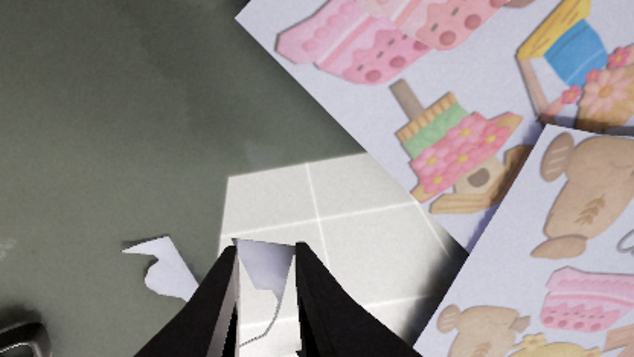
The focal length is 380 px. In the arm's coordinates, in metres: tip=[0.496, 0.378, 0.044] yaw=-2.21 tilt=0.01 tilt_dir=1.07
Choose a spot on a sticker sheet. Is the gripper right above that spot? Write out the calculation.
Sticker sheet: pixel (515, 81)
Going straight down, the gripper lands at: (265, 200)
Error right in the picture ≈ 0.078 m
Error up in the picture ≈ 0.044 m
Picture right, in the arm's axes = (cos(yaw), sin(yaw)) = (cos(-2.21), sin(-2.21)) = (-0.597, -0.803)
Picture up, in the arm's axes = (-sin(yaw), cos(yaw)) = (0.803, -0.597)
Move = error right * picture right + error up * picture up = 0.078 * (-0.597, -0.803) + 0.044 * (0.803, -0.597) = (-0.011, -0.089) m
Goal = tip + move = (0.496, 0.378) + (-0.011, -0.089) = (0.485, 0.289) m
Length of the move = sqrt((-0.011)^2 + (-0.089)^2) = 0.090 m
Lined up (within 0.02 m)? 0.090 >= 0.02, so no
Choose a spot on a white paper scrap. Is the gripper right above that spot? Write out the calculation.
White paper scrap: pixel (185, 286)
Going straight down, the gripper lands at: (265, 200)
Error right in the picture ≈ -0.033 m
Error up in the picture ≈ -0.037 m
Picture right, in the arm's axes = (cos(yaw), sin(yaw)) = (cos(-2.21), sin(-2.21)) = (-0.597, -0.803)
Picture up, in the arm's axes = (-sin(yaw), cos(yaw)) = (0.803, -0.597)
Move = error right * picture right + error up * picture up = -0.033 * (-0.597, -0.803) + (-0.037) * (0.803, -0.597) = (-0.010, 0.049) m
Goal = tip + move = (0.496, 0.378) + (-0.010, 0.049) = (0.486, 0.427) m
Length of the move = sqrt((-0.010)^2 + 0.049^2) = 0.050 m
Lined up (within 0.02 m)? 0.050 >= 0.02, so no
